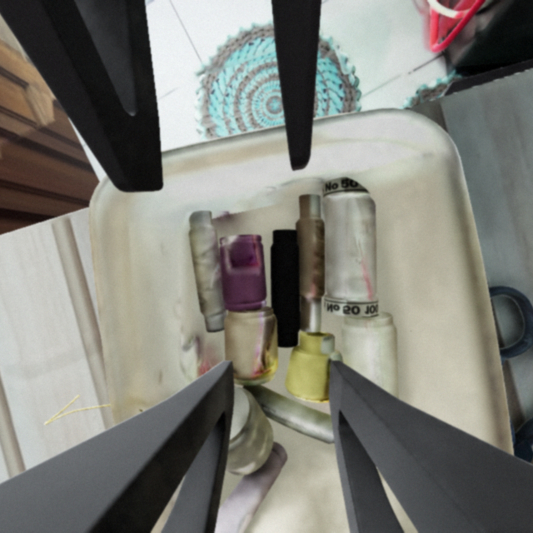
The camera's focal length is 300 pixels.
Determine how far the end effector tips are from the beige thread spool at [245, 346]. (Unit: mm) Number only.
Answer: 22
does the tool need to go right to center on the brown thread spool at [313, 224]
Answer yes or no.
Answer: Yes
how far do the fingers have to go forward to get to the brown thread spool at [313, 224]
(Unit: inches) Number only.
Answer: 1.5
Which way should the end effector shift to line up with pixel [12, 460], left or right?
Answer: left
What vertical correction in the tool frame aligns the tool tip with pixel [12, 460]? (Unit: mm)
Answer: 75 down
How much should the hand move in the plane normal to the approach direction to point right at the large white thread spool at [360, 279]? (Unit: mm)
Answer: 28 to the right, then 25 up
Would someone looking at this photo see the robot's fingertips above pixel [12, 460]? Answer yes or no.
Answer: Yes
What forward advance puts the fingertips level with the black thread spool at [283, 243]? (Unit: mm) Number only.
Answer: 36
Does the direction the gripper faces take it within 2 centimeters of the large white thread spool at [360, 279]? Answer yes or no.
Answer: No
